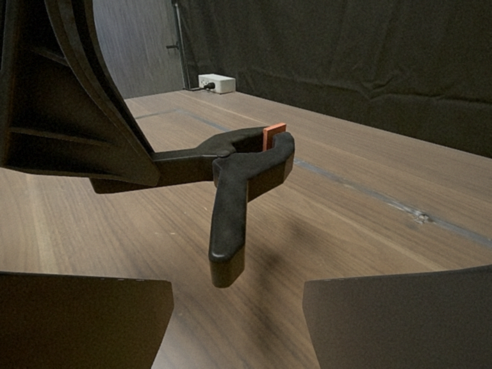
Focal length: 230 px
Question: Euclidean distance, fingertips → the big clip at (230, 164)? (in meters)
Answer: approximately 0.093 metres

Question: State the lateral offset of point (261, 223) with respect to the gripper tips. (in meters)
Answer: right 0.021 metres

Question: To line the hand up with point (1, 4), how far left or right, and how far up or down? (in meters)
Answer: left 0.090 metres, then up 0.100 metres

Question: Break down the path from the hand to point (201, 170) into its three gripper-frame parts. (in meters)
Answer: left 0.030 metres, then up 0.017 metres, then forward 0.102 metres

Question: Work out how far point (261, 223) is from the camera's viewpoint. (in meters)
Answer: approximately 0.275 metres

Question: If the hand keeps moving straight where it points, how far until the fingertips are level with point (1, 4)? (in meters)
Answer: approximately 0.040 metres

